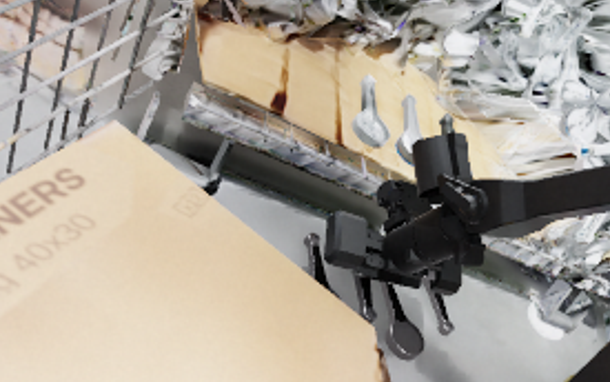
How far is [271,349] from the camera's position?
0.524 metres

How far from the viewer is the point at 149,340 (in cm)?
47.7

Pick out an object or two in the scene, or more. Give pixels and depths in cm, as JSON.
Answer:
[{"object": "connecting rod", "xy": [400, 332], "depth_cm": 91.0}, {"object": "brown cardboard carton", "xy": [187, 372], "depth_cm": 47.5}]

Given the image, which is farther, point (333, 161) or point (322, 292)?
point (333, 161)

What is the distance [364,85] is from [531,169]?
307 millimetres

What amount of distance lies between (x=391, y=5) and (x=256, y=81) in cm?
32.7

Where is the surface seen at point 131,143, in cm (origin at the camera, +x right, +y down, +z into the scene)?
(-14.5, -3.9, 59.7)

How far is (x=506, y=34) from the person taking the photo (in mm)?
1094

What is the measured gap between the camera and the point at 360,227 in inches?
31.15

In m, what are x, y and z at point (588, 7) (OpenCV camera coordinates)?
(0.458, -0.293, 1.103)

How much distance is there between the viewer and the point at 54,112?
658 mm

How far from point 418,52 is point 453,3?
0.092m

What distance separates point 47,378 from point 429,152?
46.1 centimetres

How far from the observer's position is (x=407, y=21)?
1.096 metres

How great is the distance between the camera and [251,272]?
56.5 centimetres

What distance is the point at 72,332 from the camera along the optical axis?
1.493 feet

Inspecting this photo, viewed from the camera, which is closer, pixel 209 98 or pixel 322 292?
pixel 322 292

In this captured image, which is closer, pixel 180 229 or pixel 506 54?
pixel 180 229
